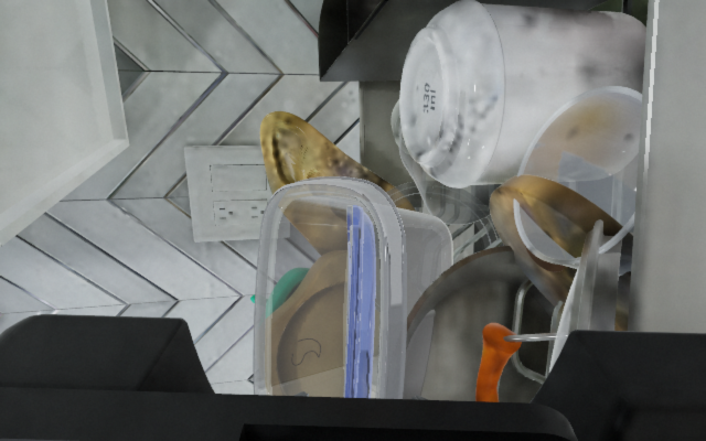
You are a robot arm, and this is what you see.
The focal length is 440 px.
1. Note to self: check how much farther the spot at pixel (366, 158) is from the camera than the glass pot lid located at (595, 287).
11.5 inches behind.
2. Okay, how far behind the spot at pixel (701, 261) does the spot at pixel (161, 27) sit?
Close to 14.4 inches.
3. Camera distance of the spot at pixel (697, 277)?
Its depth is about 4.4 inches.
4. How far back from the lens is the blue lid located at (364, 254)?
That's 5.8 inches.
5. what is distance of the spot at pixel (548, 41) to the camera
The spot at pixel (548, 41) sits about 6.8 inches away.
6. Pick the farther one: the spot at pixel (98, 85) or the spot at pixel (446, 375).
The spot at pixel (98, 85) is further.
